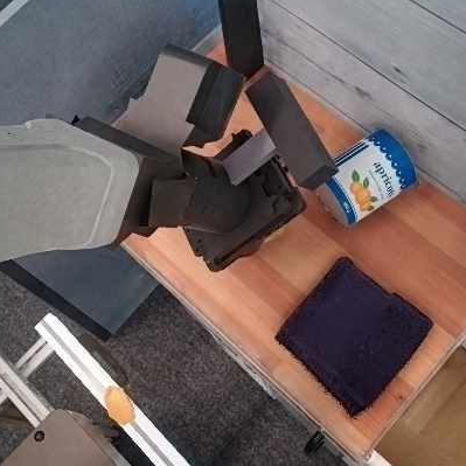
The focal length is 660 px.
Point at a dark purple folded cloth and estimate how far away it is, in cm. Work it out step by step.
Pixel: (378, 324)
Edge pixels: (304, 299), (397, 374)
Apparent size = sqrt((397 - 304)^2 + (374 - 299)^2) = 119 px
Physical size ≈ 10.3 cm
Depth = focal length * physical size / apparent size = 660 * 10.3 / 119 = 57.1 cm
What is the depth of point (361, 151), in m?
0.605
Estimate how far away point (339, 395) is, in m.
0.582
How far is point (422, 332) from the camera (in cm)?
58.7
